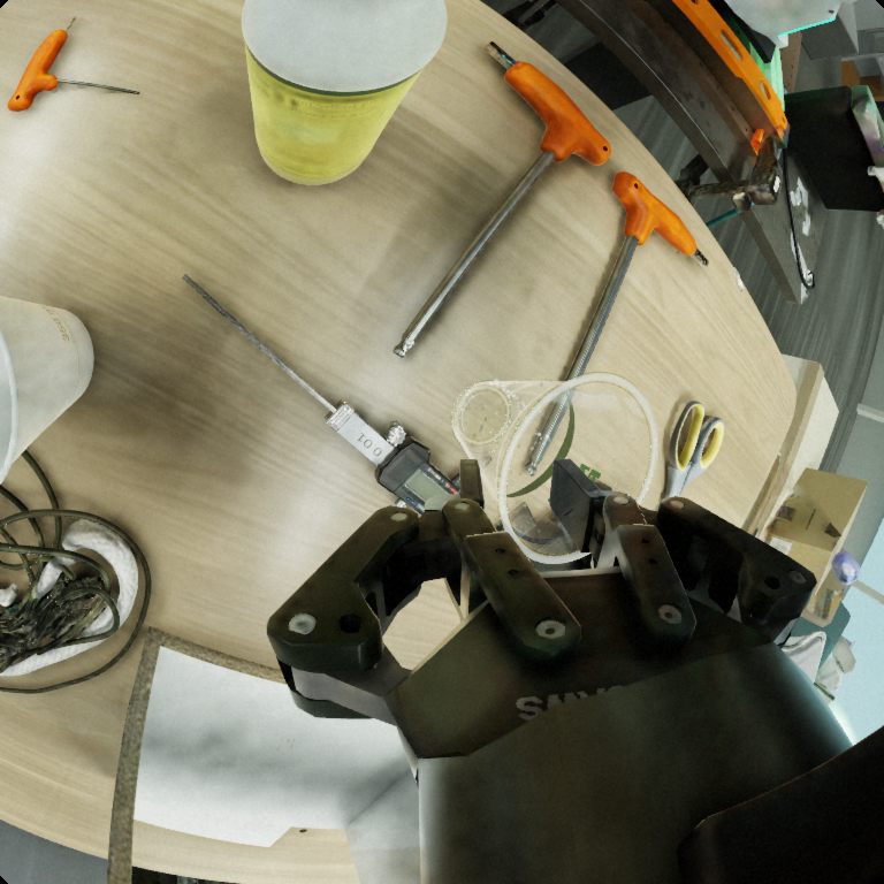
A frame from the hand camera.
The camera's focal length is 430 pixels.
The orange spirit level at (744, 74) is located 391 millimetres from the end effector's fingertips.
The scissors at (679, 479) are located 287 millimetres from the end effector's fingertips.
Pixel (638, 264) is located 238 millimetres from the end effector's fingertips.
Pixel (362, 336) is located 131 millimetres from the end effector's fingertips.
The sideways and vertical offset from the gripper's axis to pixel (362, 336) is 74 millimetres left and 47 millimetres up.
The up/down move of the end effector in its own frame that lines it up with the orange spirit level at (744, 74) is 293 millimetres up.
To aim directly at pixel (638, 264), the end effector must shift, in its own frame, up.
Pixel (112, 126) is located 300 millimetres from the end effector's fingertips.
